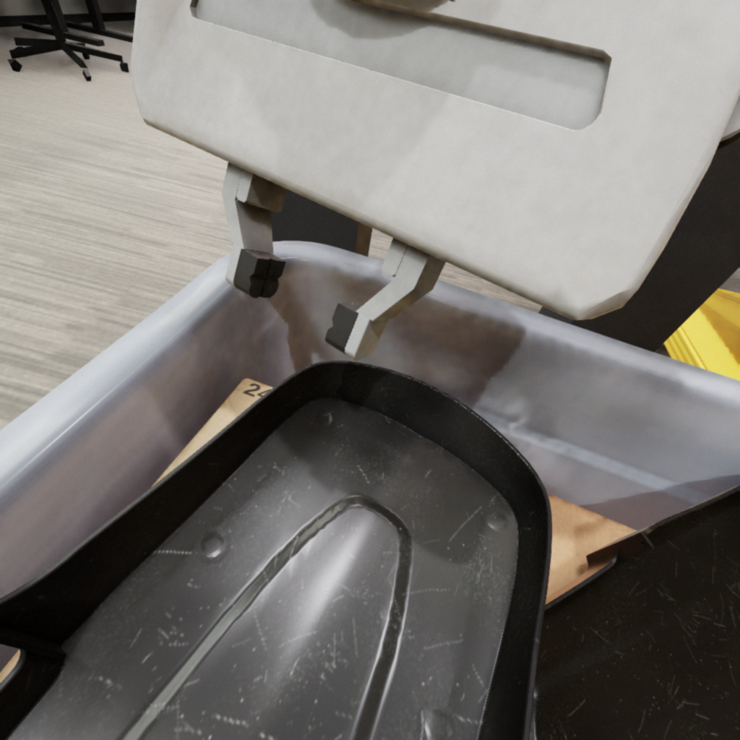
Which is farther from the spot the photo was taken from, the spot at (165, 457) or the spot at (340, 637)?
the spot at (165, 457)
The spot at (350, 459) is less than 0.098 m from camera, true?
no
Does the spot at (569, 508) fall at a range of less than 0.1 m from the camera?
no
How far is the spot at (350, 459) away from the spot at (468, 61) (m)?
0.171 m
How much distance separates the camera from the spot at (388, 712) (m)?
0.131 m
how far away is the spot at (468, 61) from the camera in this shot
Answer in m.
0.097 m
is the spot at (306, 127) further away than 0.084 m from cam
yes
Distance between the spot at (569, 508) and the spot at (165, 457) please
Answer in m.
0.253 m
